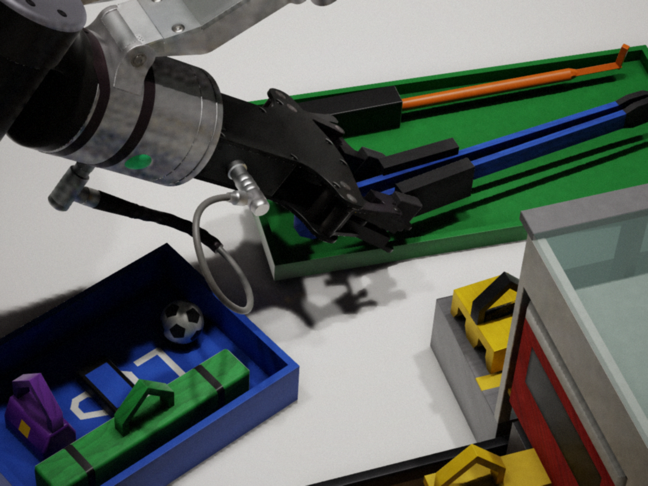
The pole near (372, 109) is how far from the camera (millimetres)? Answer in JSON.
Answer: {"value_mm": 1015}
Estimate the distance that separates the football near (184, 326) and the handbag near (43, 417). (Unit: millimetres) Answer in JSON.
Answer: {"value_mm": 86}
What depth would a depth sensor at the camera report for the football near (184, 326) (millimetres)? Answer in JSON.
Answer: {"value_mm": 904}
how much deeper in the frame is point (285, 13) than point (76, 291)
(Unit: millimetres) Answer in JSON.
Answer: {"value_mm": 158}
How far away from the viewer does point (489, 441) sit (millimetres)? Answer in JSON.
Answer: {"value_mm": 854}
